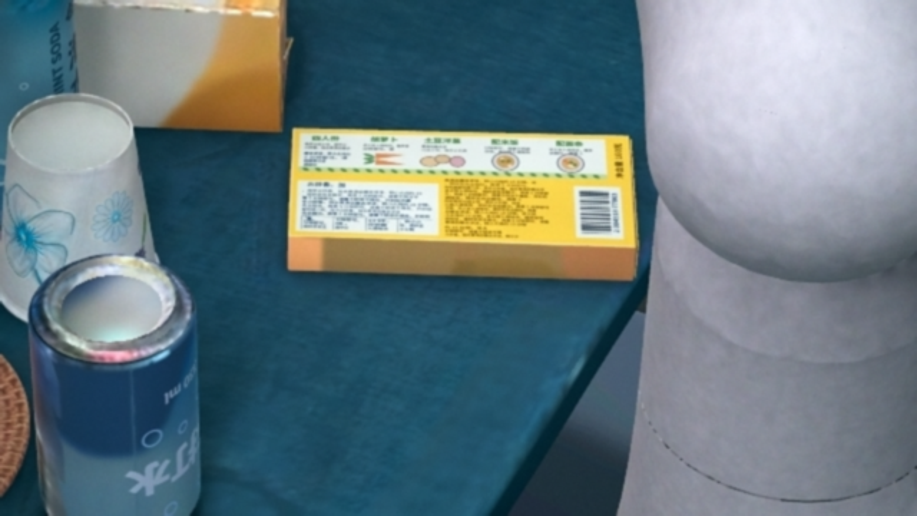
the blue can at column 116, row 324 compared to the yellow flat box at column 539, row 184, nearer: the blue can
